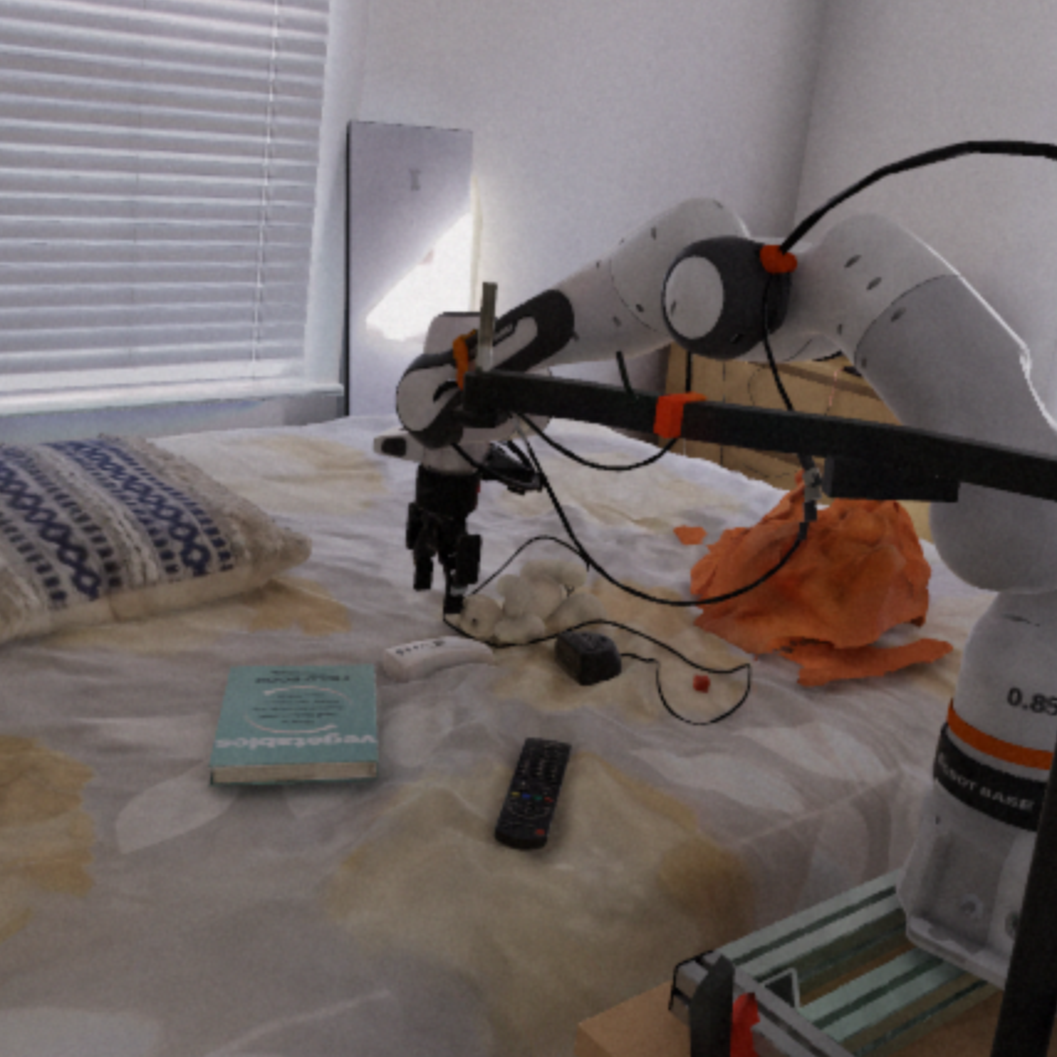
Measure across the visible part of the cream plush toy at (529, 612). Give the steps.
Physical size ≈ 8.1 cm
Edge pixels: (519, 576), (536, 638)
Size in pixels = √((536 - 519)² + (638 - 576)²) = 64 px
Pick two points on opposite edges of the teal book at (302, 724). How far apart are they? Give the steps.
Physical size ≈ 15.9 cm
Edge pixels: (217, 726), (375, 723)
Size in pixels = √((375 - 217)² + (726 - 723)²) = 158 px
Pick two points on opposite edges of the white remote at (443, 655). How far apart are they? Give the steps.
Physical size ≈ 13.1 cm
Edge pixels: (383, 668), (487, 646)
Size in pixels = √((487 - 383)² + (668 - 646)²) = 106 px
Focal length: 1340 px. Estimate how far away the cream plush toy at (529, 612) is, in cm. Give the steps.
Depth = focal length × physical size / size in pixels = 1340 × 8.1 / 64 = 169.6 cm
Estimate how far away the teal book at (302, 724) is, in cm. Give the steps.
Depth = focal length × physical size / size in pixels = 1340 × 15.9 / 158 = 134.8 cm
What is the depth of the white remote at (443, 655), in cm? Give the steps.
Depth = focal length × physical size / size in pixels = 1340 × 13.1 / 106 = 165.6 cm
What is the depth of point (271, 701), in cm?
143.0
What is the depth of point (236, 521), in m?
1.765
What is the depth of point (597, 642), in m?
1.659
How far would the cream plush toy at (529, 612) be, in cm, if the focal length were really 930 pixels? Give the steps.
Depth = focal length × physical size / size in pixels = 930 × 8.1 / 64 = 117.7 cm
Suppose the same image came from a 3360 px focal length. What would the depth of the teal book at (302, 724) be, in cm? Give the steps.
Depth = focal length × physical size / size in pixels = 3360 × 15.9 / 158 = 338.1 cm
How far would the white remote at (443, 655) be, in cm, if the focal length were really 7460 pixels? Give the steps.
Depth = focal length × physical size / size in pixels = 7460 × 13.1 / 106 = 921.9 cm
